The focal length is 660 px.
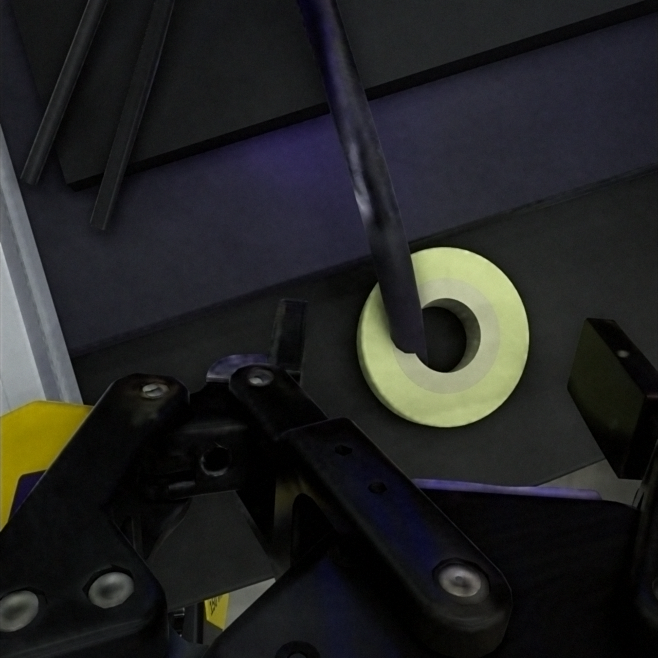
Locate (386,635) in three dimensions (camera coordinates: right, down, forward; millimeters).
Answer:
(7, 35, 75)

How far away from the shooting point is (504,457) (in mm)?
191

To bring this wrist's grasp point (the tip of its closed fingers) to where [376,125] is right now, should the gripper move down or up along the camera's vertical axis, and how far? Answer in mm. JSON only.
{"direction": "up", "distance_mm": 61}

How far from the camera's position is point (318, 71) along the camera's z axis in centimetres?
16.2

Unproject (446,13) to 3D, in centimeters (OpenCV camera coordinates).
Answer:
(3.3, -8.9, 18.5)

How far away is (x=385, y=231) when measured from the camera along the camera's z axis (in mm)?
157

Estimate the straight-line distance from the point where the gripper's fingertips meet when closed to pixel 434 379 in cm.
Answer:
1.2

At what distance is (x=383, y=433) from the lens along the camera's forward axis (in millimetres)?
191

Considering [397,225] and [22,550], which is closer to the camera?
[22,550]

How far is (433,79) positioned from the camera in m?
0.191

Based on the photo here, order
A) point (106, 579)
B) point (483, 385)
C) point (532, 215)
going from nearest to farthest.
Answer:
1. point (106, 579)
2. point (483, 385)
3. point (532, 215)

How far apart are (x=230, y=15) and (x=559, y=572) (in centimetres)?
16.6

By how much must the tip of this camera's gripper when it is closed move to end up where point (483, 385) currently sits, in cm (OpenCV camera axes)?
(1.4, 1.4, 0.4)

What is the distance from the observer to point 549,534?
9.2 centimetres

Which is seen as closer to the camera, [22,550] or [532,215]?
[22,550]

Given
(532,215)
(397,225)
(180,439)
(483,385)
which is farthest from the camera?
(532,215)

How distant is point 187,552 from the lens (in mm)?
185

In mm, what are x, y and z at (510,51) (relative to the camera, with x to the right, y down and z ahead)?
(52, -80, 190)

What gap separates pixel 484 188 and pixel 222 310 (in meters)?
0.084

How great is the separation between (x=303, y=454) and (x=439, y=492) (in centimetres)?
2.2

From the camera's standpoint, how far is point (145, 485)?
11.9 centimetres

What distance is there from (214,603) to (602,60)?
0.224m

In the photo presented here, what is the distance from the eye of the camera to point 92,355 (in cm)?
19.1

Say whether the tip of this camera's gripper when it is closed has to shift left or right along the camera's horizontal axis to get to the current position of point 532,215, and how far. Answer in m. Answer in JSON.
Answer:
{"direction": "right", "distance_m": 0.034}

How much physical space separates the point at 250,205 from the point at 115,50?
57mm

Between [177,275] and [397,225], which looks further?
[177,275]

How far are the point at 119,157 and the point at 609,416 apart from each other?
136 mm
